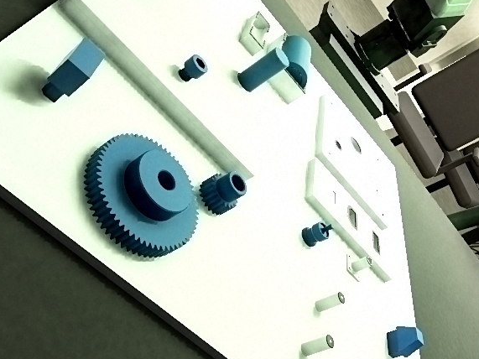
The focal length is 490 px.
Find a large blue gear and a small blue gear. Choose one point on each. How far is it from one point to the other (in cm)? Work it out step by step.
Large blue gear: pixel (159, 200), depth ~ 22.3 cm
Small blue gear: pixel (227, 194), depth ~ 27.7 cm
Offset in the image plane ~ 2.7 cm
Depth offset = 27.7 - 22.3 = 5.4 cm
Total distance = sqrt(offset in the image plane**2 + depth offset**2) = sqrt(2.7**2 + 5.4**2) = 6.0 cm
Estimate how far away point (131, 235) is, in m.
0.214
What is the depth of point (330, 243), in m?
0.383
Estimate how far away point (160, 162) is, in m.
0.236
